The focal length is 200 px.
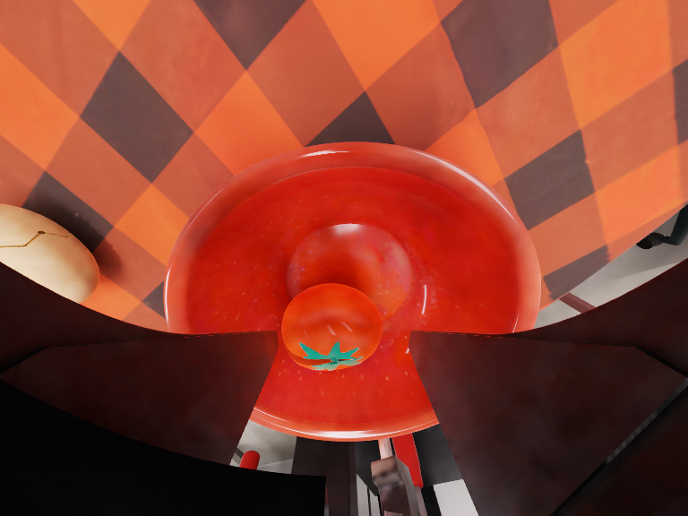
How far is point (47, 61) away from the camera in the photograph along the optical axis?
0.312 feet

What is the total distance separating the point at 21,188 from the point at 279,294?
15.7 centimetres

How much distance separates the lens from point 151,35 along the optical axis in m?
0.09

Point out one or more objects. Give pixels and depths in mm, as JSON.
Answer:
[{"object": "red tomato", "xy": [306, 362], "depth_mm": 116}]

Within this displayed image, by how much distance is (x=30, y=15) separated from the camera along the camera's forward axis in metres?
0.09

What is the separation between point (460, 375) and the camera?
0.216 ft

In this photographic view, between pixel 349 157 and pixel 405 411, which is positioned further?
pixel 405 411

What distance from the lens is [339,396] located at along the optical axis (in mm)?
141

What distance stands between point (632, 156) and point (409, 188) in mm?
138

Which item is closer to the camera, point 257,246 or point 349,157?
point 349,157

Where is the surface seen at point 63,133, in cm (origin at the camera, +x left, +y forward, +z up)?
(14.7, 10.7, 6.5)

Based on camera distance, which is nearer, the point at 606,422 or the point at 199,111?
the point at 606,422

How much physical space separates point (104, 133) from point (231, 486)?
171 mm

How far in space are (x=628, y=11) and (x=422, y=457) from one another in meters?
1.07

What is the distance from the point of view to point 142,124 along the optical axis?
0.346 feet

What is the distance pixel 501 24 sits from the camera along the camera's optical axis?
91 mm

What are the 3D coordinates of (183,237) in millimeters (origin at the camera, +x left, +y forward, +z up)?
(56, 72, 7)

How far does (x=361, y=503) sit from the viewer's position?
1338mm
